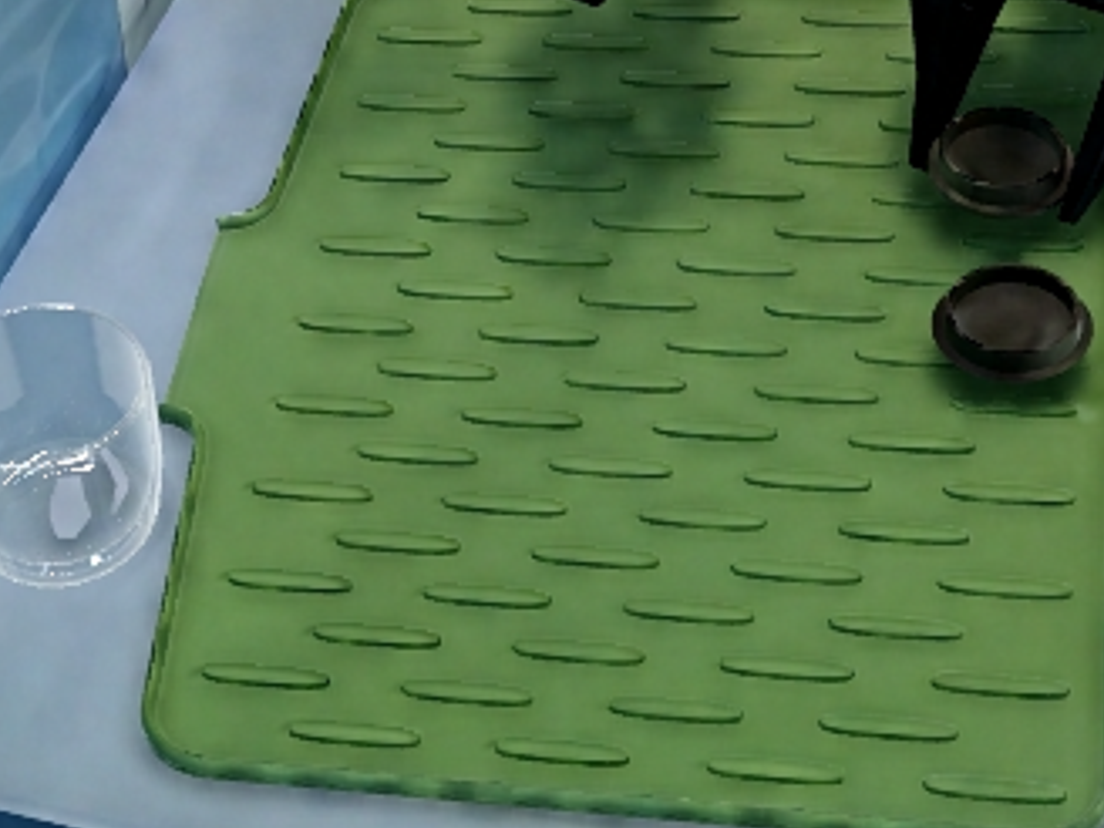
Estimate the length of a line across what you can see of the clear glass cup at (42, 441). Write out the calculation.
Physical size ≈ 9.3 cm
Edges: (23, 306), (62, 584)
Size in the image = sqrt((62 - 23)^2 + (584 - 306)^2) = 281 px
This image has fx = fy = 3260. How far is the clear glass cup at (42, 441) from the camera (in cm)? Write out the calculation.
Distance from the camera = focal length * physical size / size in the image = 3260 * 9.3 / 281 = 107.9 cm
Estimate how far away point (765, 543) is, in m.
1.06
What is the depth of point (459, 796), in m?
0.99
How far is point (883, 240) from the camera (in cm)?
115.4
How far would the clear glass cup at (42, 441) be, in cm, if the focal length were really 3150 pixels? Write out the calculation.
Distance from the camera = focal length * physical size / size in the image = 3150 * 9.3 / 281 = 104.3 cm
